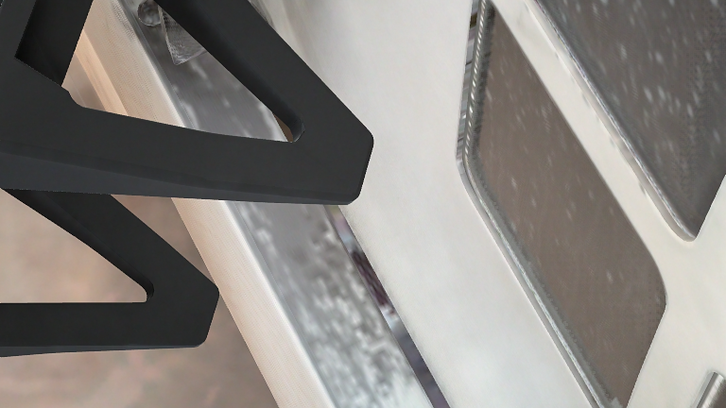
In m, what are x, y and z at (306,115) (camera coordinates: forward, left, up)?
(0.363, 0.010, 0.016)

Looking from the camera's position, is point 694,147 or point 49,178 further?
point 694,147

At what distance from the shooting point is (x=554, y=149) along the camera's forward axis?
44.4 cm

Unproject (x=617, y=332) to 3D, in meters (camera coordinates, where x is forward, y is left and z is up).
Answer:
(0.458, -0.059, -0.030)

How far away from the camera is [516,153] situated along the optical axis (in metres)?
0.47

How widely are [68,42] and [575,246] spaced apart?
0.16m

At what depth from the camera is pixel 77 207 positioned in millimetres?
444

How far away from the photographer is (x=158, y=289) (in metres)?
0.44

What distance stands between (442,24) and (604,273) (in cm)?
7.2

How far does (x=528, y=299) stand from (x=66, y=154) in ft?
0.66

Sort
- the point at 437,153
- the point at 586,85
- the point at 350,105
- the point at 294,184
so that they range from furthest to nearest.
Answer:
the point at 350,105
the point at 437,153
the point at 586,85
the point at 294,184

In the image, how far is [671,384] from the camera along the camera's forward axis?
0.43 meters

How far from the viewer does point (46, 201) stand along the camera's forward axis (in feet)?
1.46

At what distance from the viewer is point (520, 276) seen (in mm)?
507

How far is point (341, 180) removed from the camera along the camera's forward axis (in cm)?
36.3

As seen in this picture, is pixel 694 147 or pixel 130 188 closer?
pixel 130 188

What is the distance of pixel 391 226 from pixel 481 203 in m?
0.10

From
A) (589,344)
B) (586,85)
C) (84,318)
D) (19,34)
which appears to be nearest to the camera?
(19,34)

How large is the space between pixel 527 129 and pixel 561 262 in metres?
0.04

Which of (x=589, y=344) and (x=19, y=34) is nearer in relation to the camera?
(x=19, y=34)

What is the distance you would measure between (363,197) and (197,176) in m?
0.29

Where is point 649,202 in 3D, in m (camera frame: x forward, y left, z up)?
(0.391, -0.057, 0.000)

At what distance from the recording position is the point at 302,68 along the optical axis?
1.198ft
